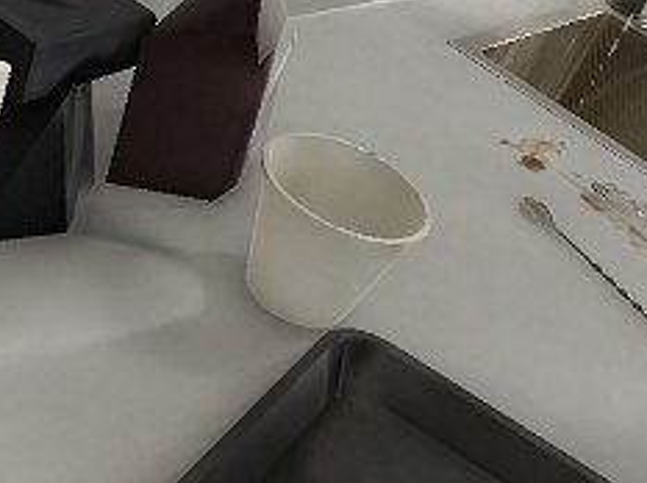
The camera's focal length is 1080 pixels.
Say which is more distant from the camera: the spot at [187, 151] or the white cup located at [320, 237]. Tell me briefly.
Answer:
the spot at [187, 151]
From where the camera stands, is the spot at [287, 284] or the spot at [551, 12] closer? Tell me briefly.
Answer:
Closer: the spot at [287, 284]
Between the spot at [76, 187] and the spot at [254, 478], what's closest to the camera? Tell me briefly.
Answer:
That would be the spot at [254, 478].
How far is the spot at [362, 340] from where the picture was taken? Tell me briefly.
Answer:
539 millimeters from the camera.
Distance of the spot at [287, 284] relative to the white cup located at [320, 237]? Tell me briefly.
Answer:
Best guess: 40 millimeters.
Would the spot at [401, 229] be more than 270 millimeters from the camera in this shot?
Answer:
yes
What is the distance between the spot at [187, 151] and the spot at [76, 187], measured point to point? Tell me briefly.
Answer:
Approximately 72 millimeters.
